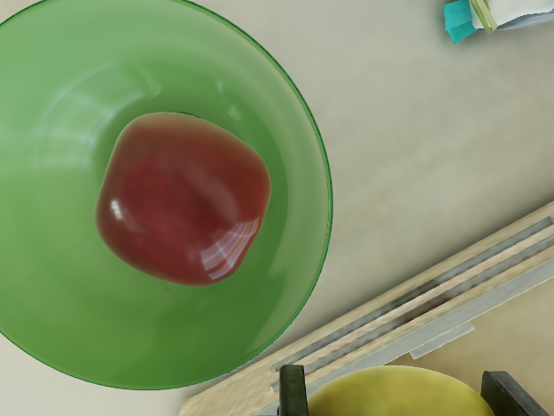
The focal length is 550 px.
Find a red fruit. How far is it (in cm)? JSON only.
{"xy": [164, 222], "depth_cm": 22.2}
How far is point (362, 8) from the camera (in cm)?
26.2
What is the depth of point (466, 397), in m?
0.15
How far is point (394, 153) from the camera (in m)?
0.28
